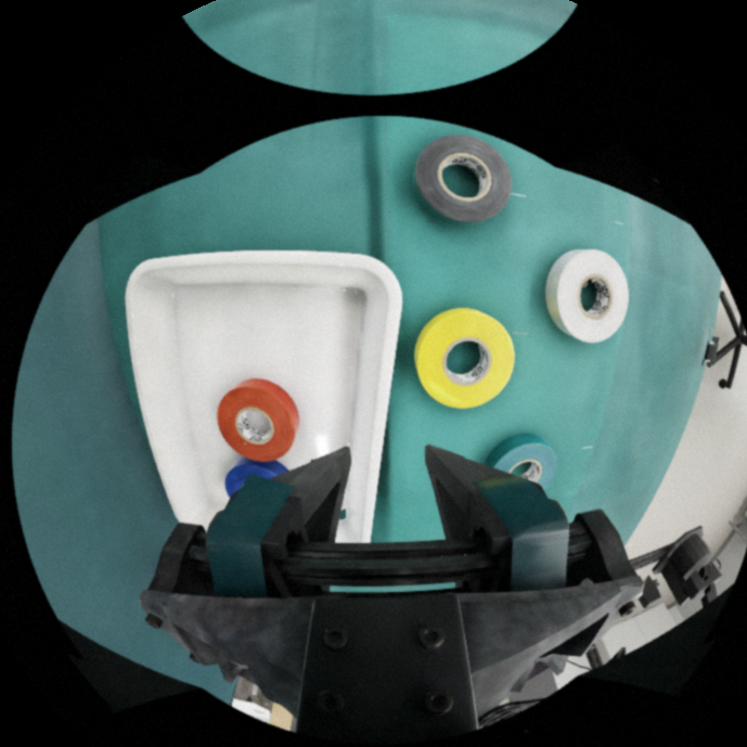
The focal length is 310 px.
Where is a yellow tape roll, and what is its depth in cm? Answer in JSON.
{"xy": [492, 335], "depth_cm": 21.1}
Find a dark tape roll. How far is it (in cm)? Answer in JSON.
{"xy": [476, 154], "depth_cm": 15.1}
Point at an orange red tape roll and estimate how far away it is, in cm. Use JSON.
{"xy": [227, 413], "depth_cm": 24.5}
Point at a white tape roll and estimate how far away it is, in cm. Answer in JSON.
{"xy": [582, 324], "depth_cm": 20.6}
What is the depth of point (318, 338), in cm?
23.8
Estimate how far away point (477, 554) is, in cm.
8.1
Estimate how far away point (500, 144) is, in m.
0.160
